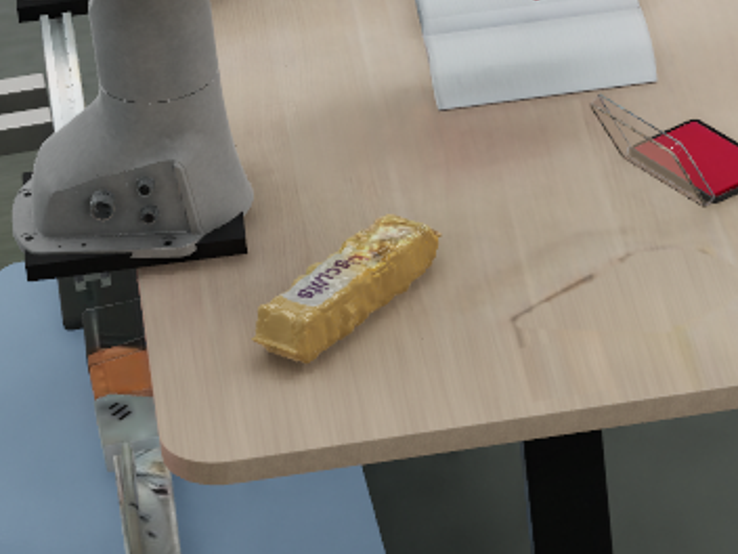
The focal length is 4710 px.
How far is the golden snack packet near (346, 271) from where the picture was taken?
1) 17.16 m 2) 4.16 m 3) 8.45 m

2)

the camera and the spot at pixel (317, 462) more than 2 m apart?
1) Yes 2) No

1)

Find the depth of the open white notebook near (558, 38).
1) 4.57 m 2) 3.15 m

1)

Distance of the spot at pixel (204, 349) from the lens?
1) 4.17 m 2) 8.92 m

1)

